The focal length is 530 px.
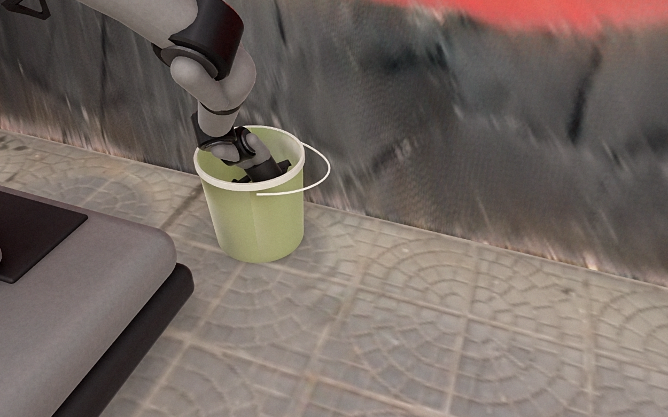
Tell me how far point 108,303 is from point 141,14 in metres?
0.376

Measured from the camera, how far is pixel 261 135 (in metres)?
1.030

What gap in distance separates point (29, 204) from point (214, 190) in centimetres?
28.2

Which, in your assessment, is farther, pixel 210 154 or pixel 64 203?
pixel 210 154

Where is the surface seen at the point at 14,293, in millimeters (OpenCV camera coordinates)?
(-416, 111, 683)

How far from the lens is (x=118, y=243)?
0.762 m

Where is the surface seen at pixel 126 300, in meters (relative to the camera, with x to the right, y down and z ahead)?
(-0.283, 0.125, 0.714)

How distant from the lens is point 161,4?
1.701ft

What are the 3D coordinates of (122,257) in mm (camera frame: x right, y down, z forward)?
(-298, 69, 740)

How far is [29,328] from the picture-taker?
641mm

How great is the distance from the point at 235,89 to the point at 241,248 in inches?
16.09

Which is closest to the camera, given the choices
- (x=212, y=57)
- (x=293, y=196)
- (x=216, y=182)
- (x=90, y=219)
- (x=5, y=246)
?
(x=212, y=57)

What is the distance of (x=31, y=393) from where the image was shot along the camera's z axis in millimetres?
592

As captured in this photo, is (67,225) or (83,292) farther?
(67,225)

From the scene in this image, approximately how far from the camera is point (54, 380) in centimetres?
61.6

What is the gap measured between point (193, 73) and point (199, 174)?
36.1 centimetres

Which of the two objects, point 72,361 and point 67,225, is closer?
point 72,361

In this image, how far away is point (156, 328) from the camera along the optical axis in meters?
0.786

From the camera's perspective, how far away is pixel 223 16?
1.835 feet

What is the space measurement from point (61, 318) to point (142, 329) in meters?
0.129

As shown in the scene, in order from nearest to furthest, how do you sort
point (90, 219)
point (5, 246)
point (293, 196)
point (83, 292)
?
point (83, 292) → point (5, 246) → point (90, 219) → point (293, 196)

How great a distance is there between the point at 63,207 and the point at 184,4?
0.449 m

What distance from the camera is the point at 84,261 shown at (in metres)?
0.732
